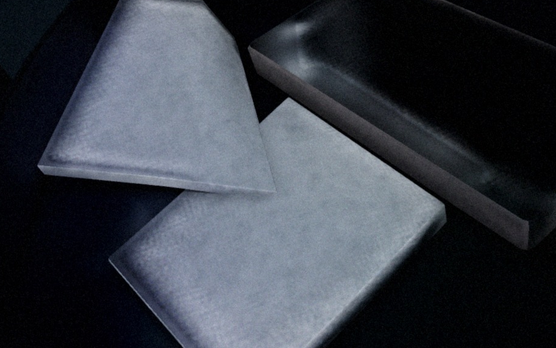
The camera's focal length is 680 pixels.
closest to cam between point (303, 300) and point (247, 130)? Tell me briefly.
point (303, 300)
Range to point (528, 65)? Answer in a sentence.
It's 10.8 inches away.
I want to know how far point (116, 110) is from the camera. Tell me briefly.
About 11.9 inches from the camera.
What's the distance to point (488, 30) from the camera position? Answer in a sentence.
That's 11.5 inches.
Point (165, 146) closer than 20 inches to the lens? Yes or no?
yes
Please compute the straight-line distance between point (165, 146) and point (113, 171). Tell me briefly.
Somewhere around 1.0 inches.
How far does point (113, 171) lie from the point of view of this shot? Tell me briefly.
Approximately 11.2 inches.
